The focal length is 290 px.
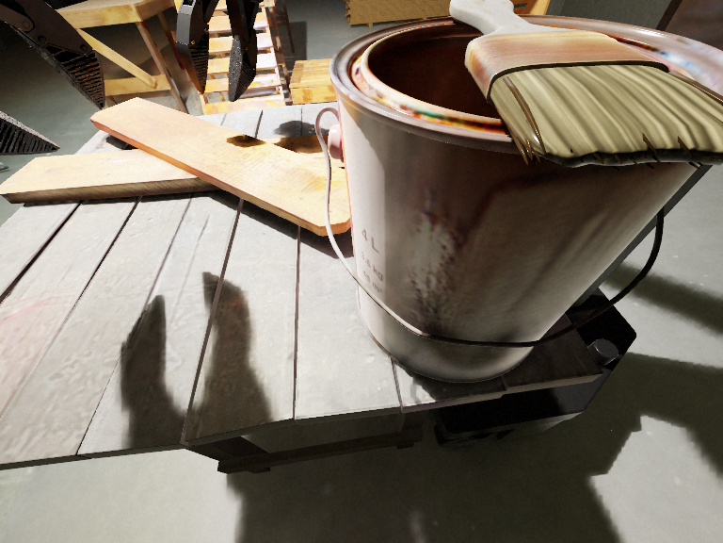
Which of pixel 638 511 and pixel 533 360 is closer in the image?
pixel 533 360

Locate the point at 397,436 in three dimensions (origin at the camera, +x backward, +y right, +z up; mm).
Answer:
(-700, 87, -396)

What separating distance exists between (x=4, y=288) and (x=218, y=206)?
0.765ft

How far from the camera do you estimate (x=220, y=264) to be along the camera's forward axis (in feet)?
1.073

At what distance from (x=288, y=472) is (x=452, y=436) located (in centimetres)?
51.6

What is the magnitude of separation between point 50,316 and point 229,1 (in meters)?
0.435

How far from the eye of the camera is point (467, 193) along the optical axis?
103mm

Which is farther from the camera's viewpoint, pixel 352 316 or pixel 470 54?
pixel 352 316

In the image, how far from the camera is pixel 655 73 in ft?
0.270

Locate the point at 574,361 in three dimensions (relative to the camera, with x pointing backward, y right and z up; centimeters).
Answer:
(-23.2, 17.0, -7.2)

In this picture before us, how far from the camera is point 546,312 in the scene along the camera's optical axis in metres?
0.155

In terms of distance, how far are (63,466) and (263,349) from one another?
121.0 centimetres

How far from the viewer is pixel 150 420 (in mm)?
223

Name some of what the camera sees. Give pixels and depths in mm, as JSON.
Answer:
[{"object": "grey handled paint brush", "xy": [602, 96], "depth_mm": 74}, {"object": "wooden plank", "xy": [175, 139], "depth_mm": 442}]

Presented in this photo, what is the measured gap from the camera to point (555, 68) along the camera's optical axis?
87mm

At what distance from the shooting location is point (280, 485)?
857mm

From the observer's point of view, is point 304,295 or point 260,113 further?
point 260,113

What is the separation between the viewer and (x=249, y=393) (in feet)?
0.757
